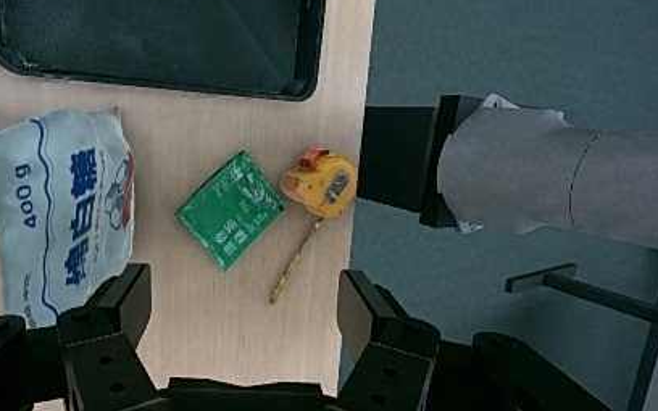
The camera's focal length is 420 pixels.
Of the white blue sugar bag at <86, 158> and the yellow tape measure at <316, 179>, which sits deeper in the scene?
yellow tape measure
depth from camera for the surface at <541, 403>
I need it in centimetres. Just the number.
9
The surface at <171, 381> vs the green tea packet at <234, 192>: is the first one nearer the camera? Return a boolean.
True
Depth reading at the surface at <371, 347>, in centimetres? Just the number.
9
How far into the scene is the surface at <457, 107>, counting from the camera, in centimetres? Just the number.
57
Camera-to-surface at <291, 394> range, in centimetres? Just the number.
8
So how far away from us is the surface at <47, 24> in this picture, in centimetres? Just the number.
27
